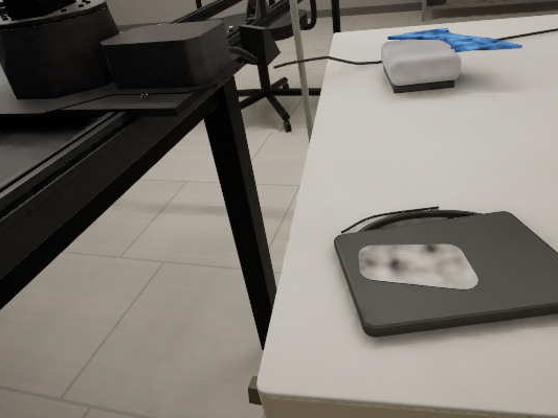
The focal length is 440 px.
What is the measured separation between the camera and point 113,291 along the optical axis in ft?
4.510

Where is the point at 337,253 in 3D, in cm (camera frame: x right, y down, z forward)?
(3.4, 2.6, 25.3)

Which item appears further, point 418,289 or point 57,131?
point 57,131

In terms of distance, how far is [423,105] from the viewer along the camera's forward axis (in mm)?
427

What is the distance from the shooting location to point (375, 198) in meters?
0.304

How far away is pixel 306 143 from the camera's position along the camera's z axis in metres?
2.048

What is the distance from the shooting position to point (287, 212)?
1594 mm

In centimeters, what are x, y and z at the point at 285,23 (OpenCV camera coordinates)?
(3.0, -85.2, 202.0)

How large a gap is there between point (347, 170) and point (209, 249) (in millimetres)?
1185

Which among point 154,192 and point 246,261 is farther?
point 154,192

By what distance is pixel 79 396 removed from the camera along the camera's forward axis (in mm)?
1072

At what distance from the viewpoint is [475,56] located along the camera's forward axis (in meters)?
0.528

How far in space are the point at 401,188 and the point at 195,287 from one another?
1.105 metres

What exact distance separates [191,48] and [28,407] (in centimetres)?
103.1

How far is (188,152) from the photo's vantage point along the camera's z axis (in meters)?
2.149

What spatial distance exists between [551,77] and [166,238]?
52.47 inches

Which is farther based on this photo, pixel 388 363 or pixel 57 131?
pixel 57 131
